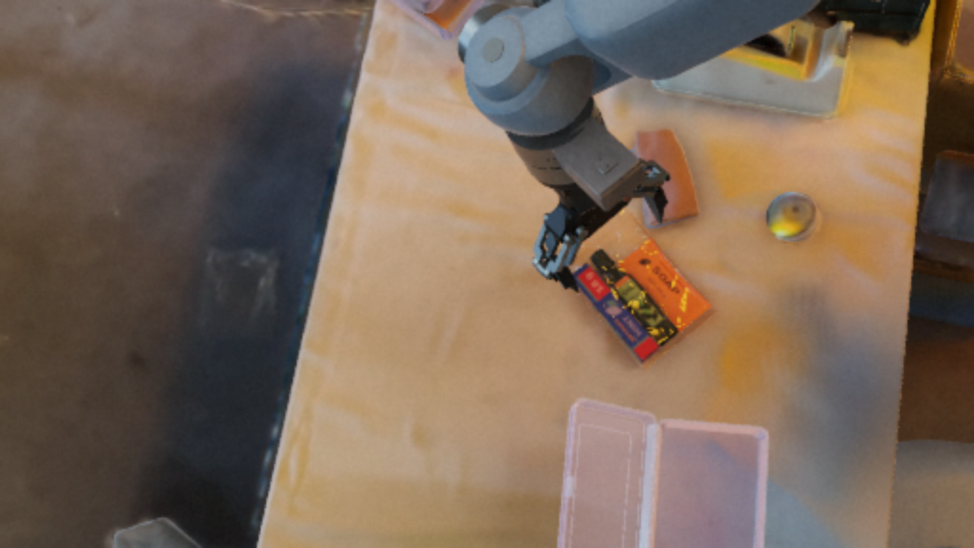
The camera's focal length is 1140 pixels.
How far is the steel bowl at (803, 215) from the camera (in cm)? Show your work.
Physical size ≈ 5.7 cm
Opposite edges: (767, 217), (823, 217)
Apparent size = 823 - 767 = 56 px
Distance = focal length * physical size / apparent size = 1140 * 5.7 / 56 = 116.0 cm
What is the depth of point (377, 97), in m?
1.297
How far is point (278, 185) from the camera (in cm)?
203.9
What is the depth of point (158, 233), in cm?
205.3
